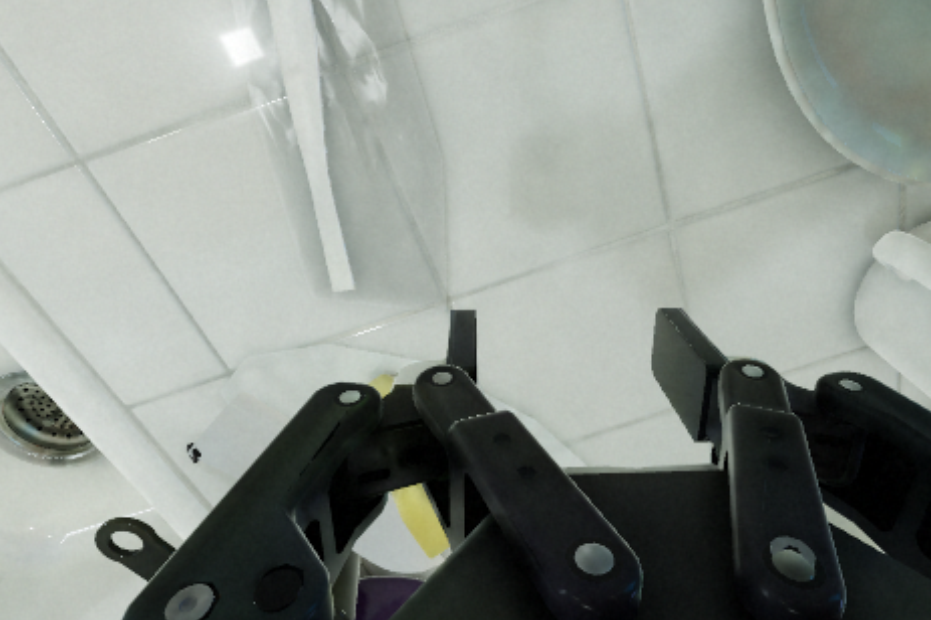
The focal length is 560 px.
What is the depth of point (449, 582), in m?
0.07
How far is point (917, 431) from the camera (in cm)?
10.4
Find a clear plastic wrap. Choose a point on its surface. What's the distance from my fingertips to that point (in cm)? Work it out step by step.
Where the fingertips would meet: pixel (562, 334), depth: about 17.2 cm
Clear plastic wrap: pixel (375, 214), depth: about 24.3 cm
Forward = object depth - fingertip depth = 24.3 - 17.2 = 7.1 cm
Right of the fingertips: about -7.4 cm
Down from the fingertips: about -4.4 cm
Straight-line distance = sqrt(forward^2 + right^2 + down^2) = sqrt(7.1^2 + (-7.4)^2 + (-4.4)^2) = 11.2 cm
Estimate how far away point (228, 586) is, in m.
0.07
